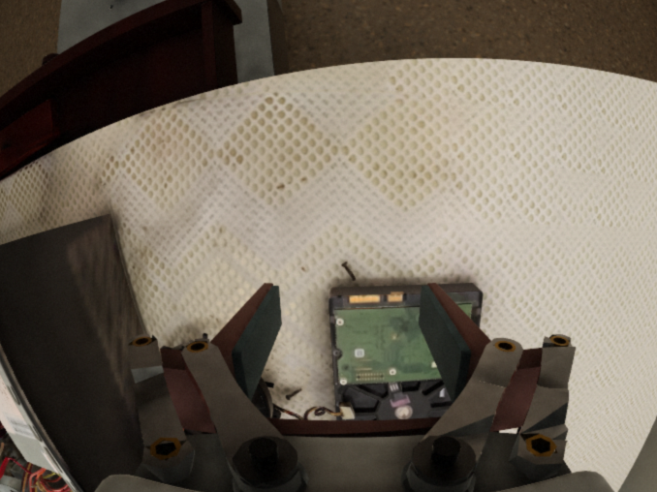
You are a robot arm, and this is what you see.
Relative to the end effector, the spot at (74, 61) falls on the left.
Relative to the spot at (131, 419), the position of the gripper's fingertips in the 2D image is higher.
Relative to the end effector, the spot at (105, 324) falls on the left.
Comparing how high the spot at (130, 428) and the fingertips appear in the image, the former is lower.
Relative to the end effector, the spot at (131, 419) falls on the left.
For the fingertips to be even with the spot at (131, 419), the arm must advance 0.9 cm.
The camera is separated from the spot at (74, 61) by 20.1 cm.
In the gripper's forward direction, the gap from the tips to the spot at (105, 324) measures 2.5 cm.
